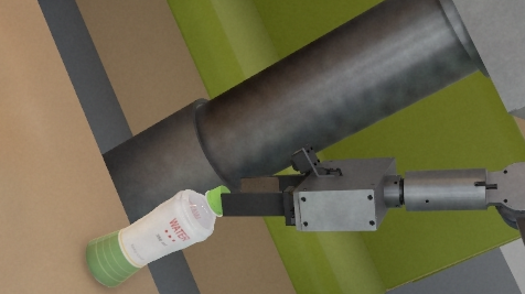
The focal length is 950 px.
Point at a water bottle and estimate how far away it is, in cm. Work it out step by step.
Location: (163, 233)
Edges: (142, 217), (163, 256)
Apparent span = sqrt((163 - 142)^2 + (256 - 217)^2) = 44 px
Physical span ≈ 5.3 cm
Distance = focal length * physical span / apparent span = 950 * 5.3 / 44 = 114.4 cm
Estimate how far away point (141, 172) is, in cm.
135.3
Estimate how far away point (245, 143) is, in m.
1.285
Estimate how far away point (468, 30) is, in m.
1.109
